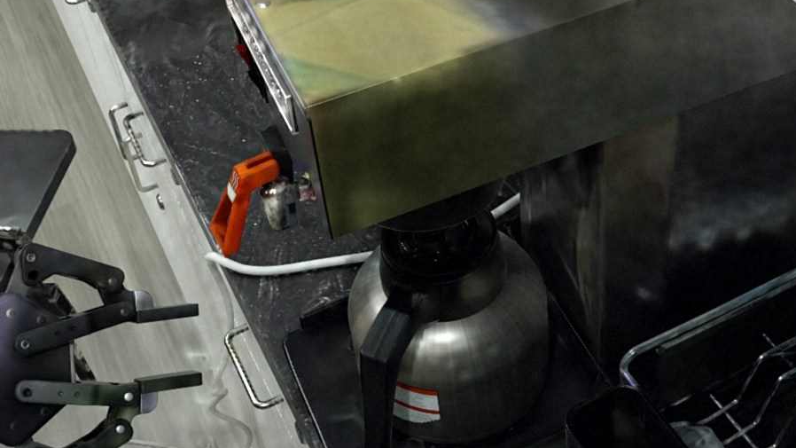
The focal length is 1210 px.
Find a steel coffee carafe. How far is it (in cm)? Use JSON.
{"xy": [455, 368], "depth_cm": 92.3}
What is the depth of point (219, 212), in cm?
72.7
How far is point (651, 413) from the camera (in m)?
0.836
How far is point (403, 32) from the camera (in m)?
0.707
